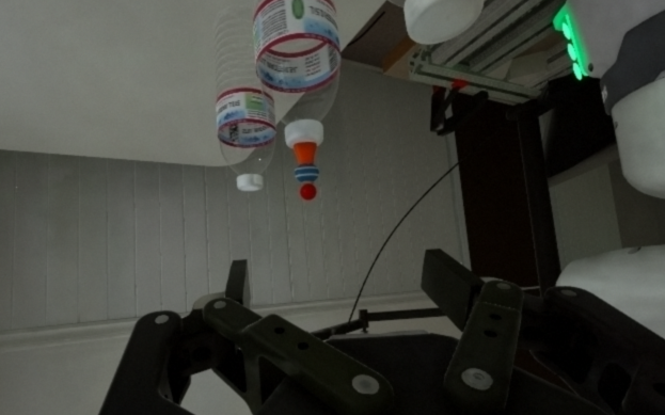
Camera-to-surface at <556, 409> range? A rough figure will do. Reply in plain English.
8 cm.
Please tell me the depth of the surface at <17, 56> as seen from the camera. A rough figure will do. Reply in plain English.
I'd say 37 cm.
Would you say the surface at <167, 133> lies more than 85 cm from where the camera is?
no
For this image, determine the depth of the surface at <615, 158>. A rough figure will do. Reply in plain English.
73 cm from the camera.
